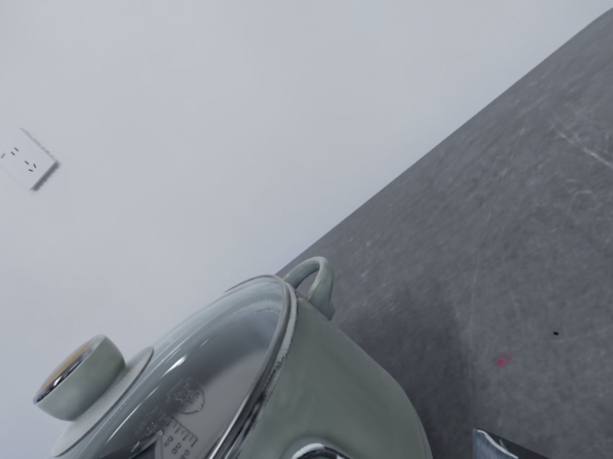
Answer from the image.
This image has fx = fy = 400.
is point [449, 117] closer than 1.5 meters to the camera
Yes
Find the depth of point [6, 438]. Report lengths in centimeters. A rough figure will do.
Point [6, 438] is at a depth of 104 centimeters.
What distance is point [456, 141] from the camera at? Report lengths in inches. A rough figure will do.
Point [456, 141] has a depth from the camera of 26 inches.
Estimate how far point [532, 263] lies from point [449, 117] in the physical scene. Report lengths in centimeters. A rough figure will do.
Measured in 3D, the distance from point [449, 117] to point [532, 263] is 47 centimeters.
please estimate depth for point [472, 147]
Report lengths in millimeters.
Point [472, 147] lies at roughly 591 millimeters from the camera.
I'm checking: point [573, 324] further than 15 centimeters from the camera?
Yes
